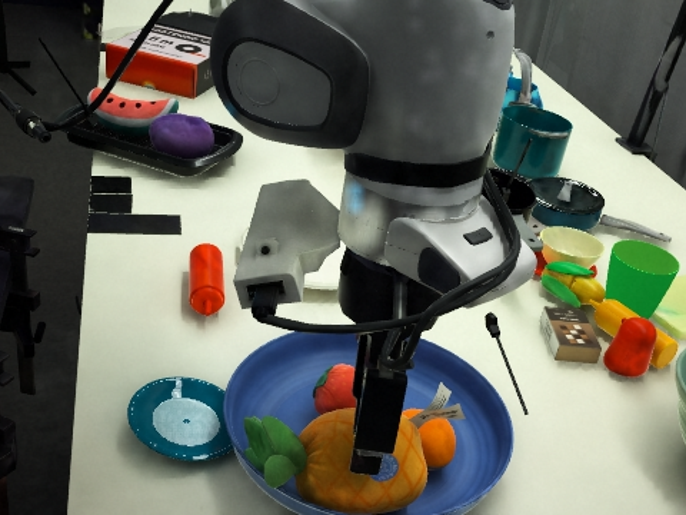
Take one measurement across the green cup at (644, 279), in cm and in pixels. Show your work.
Physical span: about 7.0 cm
Edge pixels: (608, 262), (667, 290)
Span in pixels = sqrt((667 - 608)^2 + (290 - 262)^2) = 65 px
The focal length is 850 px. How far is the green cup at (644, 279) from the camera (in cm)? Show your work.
Depth = focal length * physical span / span in pixels = 850 * 7.0 / 65 = 91.5 cm
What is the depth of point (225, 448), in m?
0.704
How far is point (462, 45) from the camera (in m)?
0.454
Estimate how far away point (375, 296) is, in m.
0.546
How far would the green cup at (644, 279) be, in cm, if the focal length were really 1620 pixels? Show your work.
Depth = focal length * physical span / span in pixels = 1620 * 7.0 / 65 = 174.5 cm
